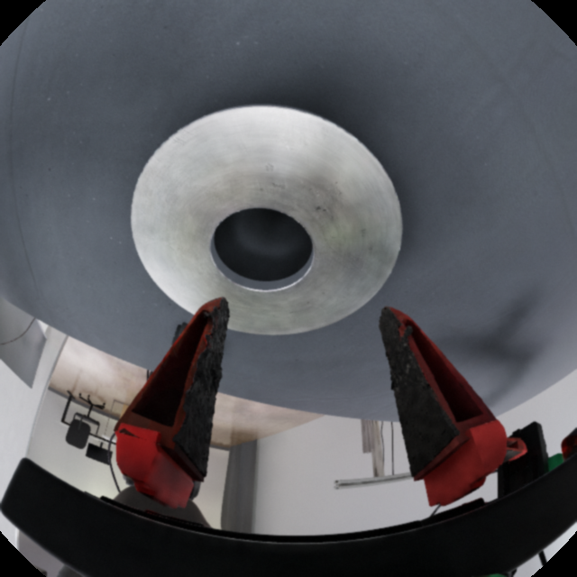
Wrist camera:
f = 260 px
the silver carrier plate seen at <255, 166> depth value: 4in
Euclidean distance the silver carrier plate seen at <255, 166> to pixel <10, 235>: 10in
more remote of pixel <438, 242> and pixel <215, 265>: Pixel <438, 242>
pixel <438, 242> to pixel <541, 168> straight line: 4in
